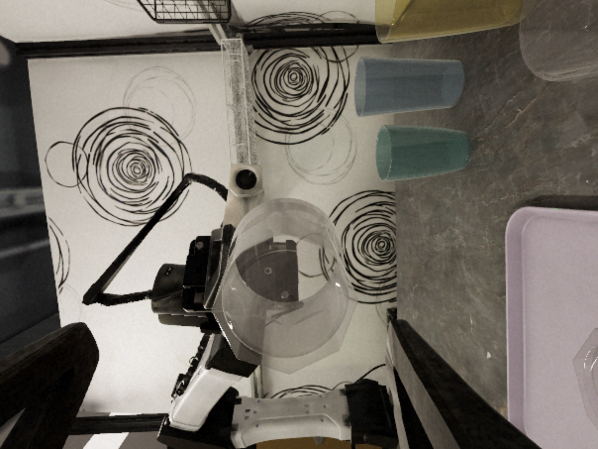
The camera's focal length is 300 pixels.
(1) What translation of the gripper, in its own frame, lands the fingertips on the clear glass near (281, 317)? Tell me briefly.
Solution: Go 10 mm right, 30 mm down and 36 mm forward.
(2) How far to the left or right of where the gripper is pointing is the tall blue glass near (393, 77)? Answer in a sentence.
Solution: The side-to-side move that centers the gripper on the tall blue glass near (393, 77) is 143 mm right.
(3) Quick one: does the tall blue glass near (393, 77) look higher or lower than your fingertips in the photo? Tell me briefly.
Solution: The tall blue glass near (393, 77) is higher in the photo.
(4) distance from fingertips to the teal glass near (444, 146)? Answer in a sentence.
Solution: Measured at the fingertips, my distance to the teal glass near (444, 146) is 383 mm.
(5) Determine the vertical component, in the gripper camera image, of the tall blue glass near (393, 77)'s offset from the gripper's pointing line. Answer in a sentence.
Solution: In the wrist view, the vertical jog that puts the tool tip in line with the tall blue glass near (393, 77) is 48 mm up.
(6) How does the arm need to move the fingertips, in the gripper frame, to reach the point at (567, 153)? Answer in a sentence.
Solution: The hand-frame displacement from the fingertips to the point at (567, 153) is 252 mm right, 0 mm up and 188 mm forward.
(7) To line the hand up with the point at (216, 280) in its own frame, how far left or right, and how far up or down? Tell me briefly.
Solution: Move 45 mm left and 72 mm down.
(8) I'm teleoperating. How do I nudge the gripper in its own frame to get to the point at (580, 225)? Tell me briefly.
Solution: Shift 252 mm right, 50 mm down and 149 mm forward.
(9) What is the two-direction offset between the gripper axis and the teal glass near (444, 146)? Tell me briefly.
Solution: It's 207 mm right and 33 mm down.
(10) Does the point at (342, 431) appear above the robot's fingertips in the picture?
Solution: No.
